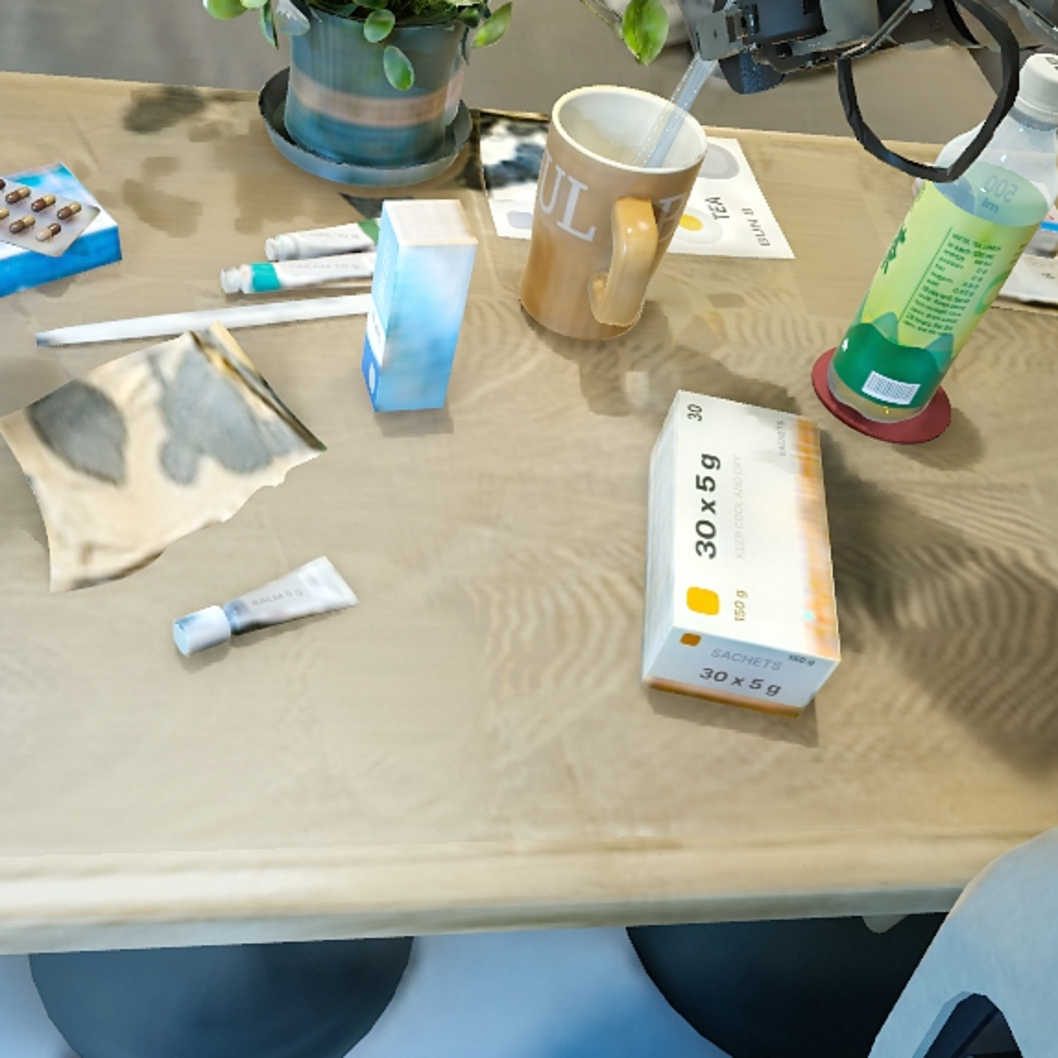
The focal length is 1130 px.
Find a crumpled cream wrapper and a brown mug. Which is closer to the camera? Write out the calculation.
Crumpled cream wrapper: at (95, 479), depth ≈ 55.7 cm
Brown mug: at (591, 292), depth ≈ 65.6 cm
Compare the depths: 55.7 < 65.6
Closer: crumpled cream wrapper
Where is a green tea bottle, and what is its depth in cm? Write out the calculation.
Position in the image: (953, 233)
Endpoints: (856, 409), (1034, 118)
Size in pixels = sqrt((1034 - 856)^2 + (409 - 118)^2) = 341 px
Physical size ≈ 18.5 cm
Depth = focal length * physical size / size in pixels = 1130 * 18.5 / 341 = 61.3 cm
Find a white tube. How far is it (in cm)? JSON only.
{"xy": [300, 270], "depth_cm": 70.1}
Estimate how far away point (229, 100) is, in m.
0.842
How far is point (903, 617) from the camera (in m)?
0.598
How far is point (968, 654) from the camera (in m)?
0.588
